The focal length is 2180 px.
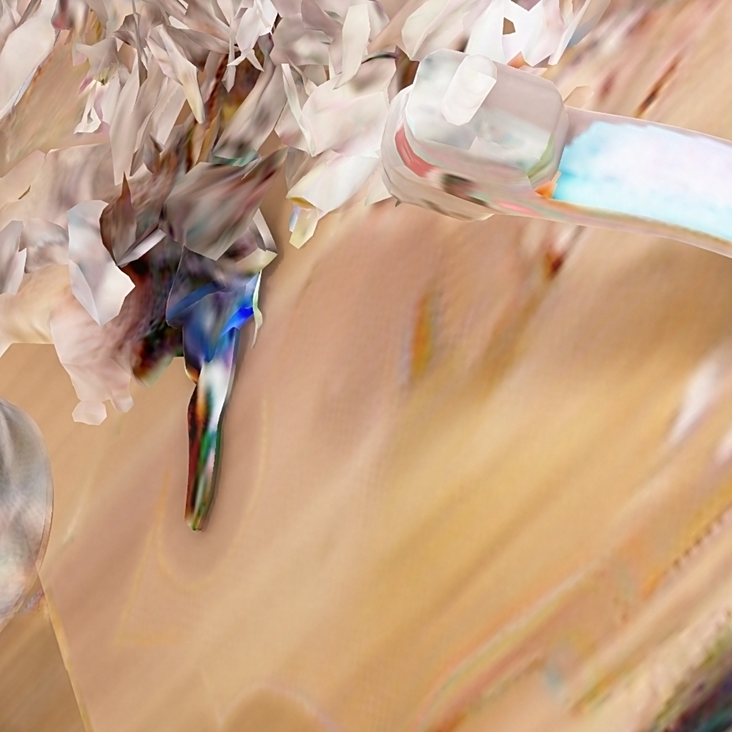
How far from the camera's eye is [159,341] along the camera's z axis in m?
0.63

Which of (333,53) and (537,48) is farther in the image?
(333,53)

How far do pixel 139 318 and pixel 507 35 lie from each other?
15.3cm

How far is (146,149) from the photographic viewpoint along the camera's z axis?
0.65 metres

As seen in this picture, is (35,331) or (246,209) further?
(35,331)

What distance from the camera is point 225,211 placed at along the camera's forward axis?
23.90 inches

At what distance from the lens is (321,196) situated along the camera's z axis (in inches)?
23.40

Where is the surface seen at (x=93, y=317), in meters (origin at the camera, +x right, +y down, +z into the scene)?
(-0.081, -0.015, 0.648)

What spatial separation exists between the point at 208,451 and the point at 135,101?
128 millimetres

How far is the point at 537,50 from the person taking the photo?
543 millimetres

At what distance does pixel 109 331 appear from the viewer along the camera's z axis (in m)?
0.65

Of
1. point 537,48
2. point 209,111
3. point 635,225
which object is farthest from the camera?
point 209,111

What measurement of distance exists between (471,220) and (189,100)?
175 millimetres

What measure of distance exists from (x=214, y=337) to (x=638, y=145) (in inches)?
7.86

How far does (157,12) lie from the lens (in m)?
0.65

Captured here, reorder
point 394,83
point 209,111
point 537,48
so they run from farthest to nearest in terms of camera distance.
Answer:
point 209,111 → point 394,83 → point 537,48

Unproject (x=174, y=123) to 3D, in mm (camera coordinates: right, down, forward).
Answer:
(-57, -72, 649)

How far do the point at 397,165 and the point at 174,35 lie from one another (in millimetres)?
196

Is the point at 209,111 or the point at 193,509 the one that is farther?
the point at 209,111

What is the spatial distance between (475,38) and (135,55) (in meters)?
0.16

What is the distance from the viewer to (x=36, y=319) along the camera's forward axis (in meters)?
0.68

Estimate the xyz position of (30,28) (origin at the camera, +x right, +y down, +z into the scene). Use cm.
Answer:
(-11.2, -11.3, 73.0)

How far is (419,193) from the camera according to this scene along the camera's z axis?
19.01 inches
